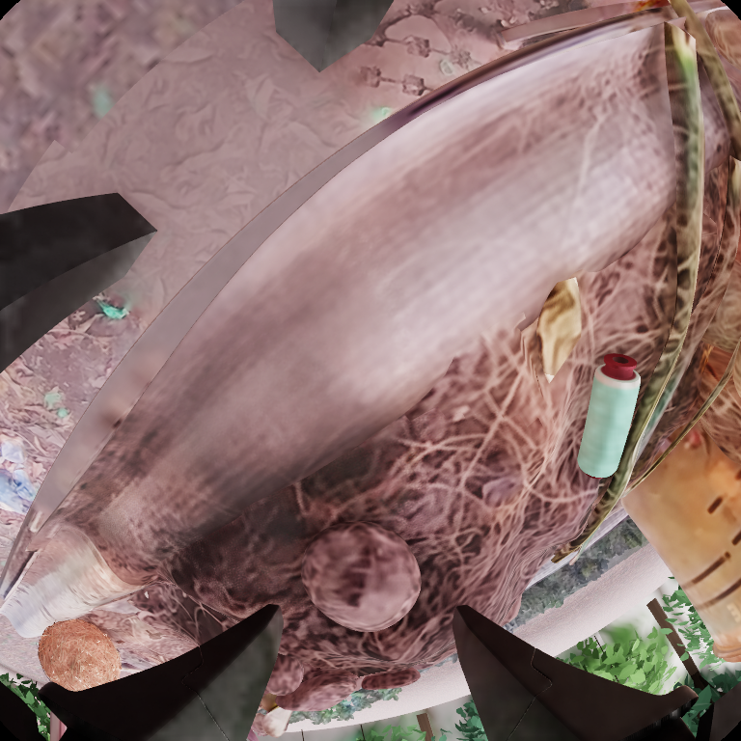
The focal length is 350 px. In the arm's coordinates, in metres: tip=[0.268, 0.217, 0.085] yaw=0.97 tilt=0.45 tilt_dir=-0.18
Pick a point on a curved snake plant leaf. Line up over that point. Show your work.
Curved snake plant leaf: pixel (703, 408)
Going straight down, the gripper lands at: (365, 606)
Error right in the picture ≈ 0.185 m
Error up in the picture ≈ 0.035 m
Picture right, in the arm's axes = (cos(yaw), sin(yaw)) = (cos(0.97), sin(0.97)) = (0.565, 0.825)
Picture up, in the arm's axes = (-sin(yaw), cos(yaw)) = (-0.825, 0.565)
Move = error right · picture right + error up · picture up = 0.185 · (0.565, 0.825) + 0.035 · (-0.825, 0.565) = (0.076, 0.172) m
Goal = tip + move = (0.268, 0.217) + (0.076, 0.172) = (0.344, 0.389) m
Length of the move = √(0.076² + 0.172²) = 0.188 m
Lined up before moving (within 0.02 m)? 0.188 ≥ 0.02, so no
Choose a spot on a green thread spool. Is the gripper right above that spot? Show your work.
Green thread spool: pixel (615, 420)
Going straight down, the gripper lands at: (365, 606)
Error right in the picture ≈ 0.102 m
Error up in the picture ≈ 0.043 m
Picture right, in the arm's axes = (cos(yaw), sin(yaw)) = (cos(0.97), sin(0.97)) = (0.565, 0.825)
Picture up, in the arm's axes = (-sin(yaw), cos(yaw)) = (-0.825, 0.565)
Move = error right · picture right + error up · picture up = 0.102 · (0.565, 0.825) + 0.043 · (-0.825, 0.565) = (0.022, 0.108) m
Goal = tip + move = (0.268, 0.217) + (0.022, 0.108) = (0.290, 0.325) m
Length of the move = √(0.022² + 0.108²) = 0.110 m
Lined up (within 0.02 m)? 0.110 ≥ 0.02, so no
